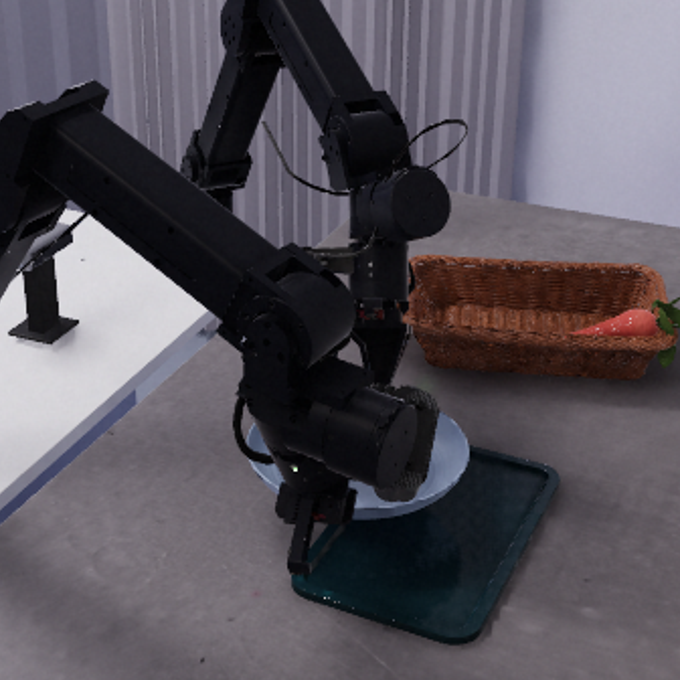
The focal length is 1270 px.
The real-world distance between the red carrot at (626,326) and point (399,565) is approximately 0.406 m.
The real-world distance between point (209,642) and the brown wicker basket at (500,304) is approximately 0.638 m.
The real-world distance between point (438,304) and point (249,589) is approximately 0.546 m.
The real-world distance between point (179,423) and point (126,164) is approximately 0.450 m.
Between the brown wicker basket at (500,304) and point (399,565), the lens is nearest to point (399,565).
Point (438,304) has a depth from the camera of 1.501 m.
The image puts the red carrot at (626,326) at a depth of 1.331 m.
The estimated depth of point (209,642) from the camera is 0.997 m.
